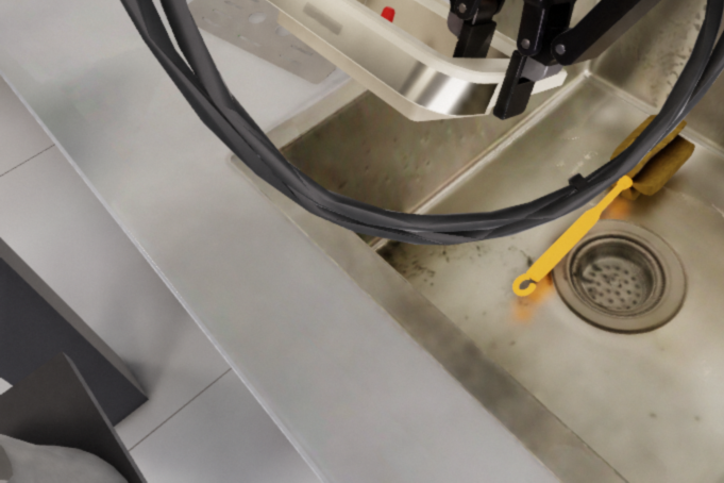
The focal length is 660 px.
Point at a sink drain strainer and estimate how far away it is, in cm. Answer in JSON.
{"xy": [607, 279], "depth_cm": 59.8}
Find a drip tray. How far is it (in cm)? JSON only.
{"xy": [343, 5], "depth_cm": 34.3}
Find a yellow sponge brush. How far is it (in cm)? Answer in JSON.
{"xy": [651, 175], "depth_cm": 60.2}
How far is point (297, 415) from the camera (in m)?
0.35
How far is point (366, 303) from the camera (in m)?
0.39
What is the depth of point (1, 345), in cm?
92.9
